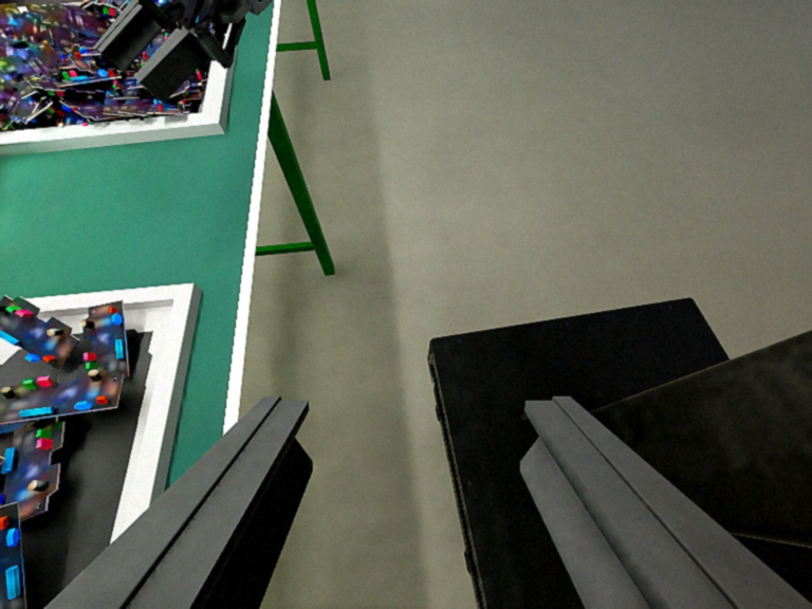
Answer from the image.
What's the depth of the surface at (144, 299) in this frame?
36.5 cm
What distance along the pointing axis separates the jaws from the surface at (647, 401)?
26.8 cm
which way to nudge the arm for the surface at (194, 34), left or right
Left
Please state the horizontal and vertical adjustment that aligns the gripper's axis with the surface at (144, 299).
Left 27.9 cm and down 1.7 cm
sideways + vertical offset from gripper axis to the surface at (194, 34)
Left 17.7 cm and up 21.2 cm
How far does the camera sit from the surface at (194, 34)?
28.4 cm
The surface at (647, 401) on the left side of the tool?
No
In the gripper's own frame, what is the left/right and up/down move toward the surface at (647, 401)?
Right 26.8 cm and down 13.3 cm
